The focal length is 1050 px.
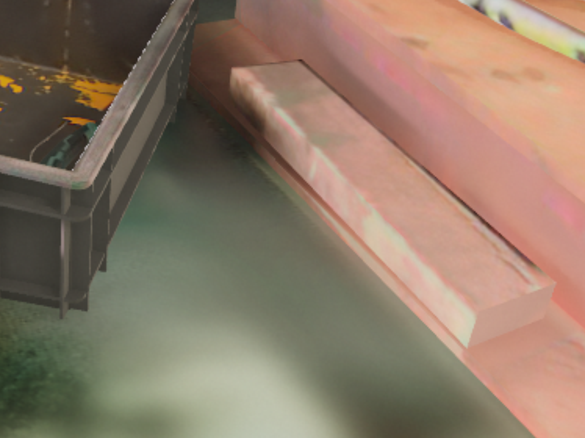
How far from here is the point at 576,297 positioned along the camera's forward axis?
0.756m

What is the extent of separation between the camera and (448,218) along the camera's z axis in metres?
0.787

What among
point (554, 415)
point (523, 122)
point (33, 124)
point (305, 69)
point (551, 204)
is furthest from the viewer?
point (305, 69)

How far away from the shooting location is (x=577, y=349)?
0.734 meters

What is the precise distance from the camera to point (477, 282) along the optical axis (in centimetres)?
72.7

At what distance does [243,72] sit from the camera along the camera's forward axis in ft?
3.044

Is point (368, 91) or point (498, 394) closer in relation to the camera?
point (498, 394)

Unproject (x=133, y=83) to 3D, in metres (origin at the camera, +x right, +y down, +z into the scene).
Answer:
(-0.111, -0.095, 0.747)

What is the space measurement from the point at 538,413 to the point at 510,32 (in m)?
0.268

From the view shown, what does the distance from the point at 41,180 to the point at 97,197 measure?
4.5cm

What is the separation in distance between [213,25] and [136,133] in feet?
0.922

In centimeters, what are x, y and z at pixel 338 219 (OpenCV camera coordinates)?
(3.6, 0.1, 82.4)

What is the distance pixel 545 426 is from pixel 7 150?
0.470m

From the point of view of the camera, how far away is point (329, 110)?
0.895 m

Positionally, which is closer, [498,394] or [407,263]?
[498,394]

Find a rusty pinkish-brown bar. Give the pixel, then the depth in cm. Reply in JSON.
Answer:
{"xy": [310, 118], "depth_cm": 88.0}

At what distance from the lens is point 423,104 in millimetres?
860

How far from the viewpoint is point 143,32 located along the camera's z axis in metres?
0.936
